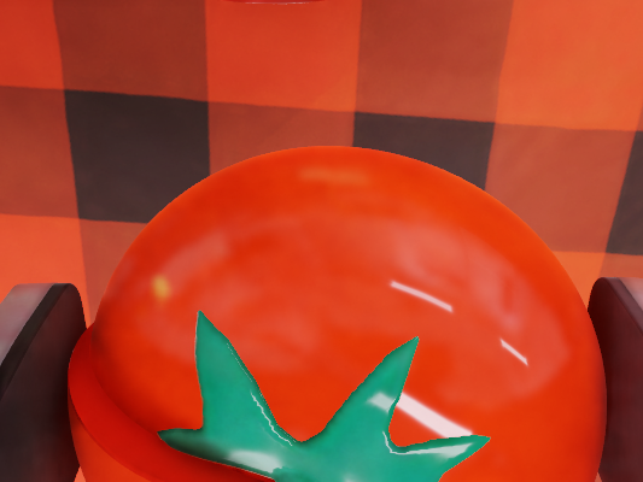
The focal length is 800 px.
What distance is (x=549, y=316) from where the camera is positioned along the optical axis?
7.7cm

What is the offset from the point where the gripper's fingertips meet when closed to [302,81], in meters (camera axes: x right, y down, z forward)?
(-0.007, -0.055, 0.116)

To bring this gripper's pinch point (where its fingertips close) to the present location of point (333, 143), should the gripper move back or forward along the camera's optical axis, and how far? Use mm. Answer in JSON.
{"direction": "forward", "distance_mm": 124}

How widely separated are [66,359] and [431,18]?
15.3 centimetres

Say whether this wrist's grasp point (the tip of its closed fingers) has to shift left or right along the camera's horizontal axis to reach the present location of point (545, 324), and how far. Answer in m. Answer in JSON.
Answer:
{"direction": "right", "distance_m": 0.020}

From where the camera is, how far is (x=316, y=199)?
7.9 cm

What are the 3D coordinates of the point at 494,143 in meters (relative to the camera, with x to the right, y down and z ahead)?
(0.050, -0.028, 0.229)

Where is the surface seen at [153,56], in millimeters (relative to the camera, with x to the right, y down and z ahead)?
(-45, -50, 217)

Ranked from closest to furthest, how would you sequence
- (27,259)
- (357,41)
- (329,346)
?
(329,346) < (357,41) < (27,259)

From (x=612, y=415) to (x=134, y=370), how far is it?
5.2 cm

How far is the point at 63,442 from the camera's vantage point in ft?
0.29

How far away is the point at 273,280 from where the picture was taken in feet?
0.25

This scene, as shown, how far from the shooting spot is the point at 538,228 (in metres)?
0.24

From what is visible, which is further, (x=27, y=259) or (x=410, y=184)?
(x=27, y=259)

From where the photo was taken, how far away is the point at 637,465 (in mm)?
82

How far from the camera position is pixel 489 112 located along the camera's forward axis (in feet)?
0.74

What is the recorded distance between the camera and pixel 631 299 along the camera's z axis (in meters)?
0.09

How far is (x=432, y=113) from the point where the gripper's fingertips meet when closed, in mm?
132

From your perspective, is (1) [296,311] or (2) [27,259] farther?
(2) [27,259]

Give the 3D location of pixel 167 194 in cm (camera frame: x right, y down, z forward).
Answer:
(-4.6, -1.4, 23.7)

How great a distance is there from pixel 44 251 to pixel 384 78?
0.381 feet

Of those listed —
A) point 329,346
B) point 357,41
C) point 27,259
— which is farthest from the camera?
point 27,259

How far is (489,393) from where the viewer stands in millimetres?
73

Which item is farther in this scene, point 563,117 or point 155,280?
point 563,117

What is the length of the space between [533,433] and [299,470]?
0.074ft

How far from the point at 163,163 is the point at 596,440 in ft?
0.57
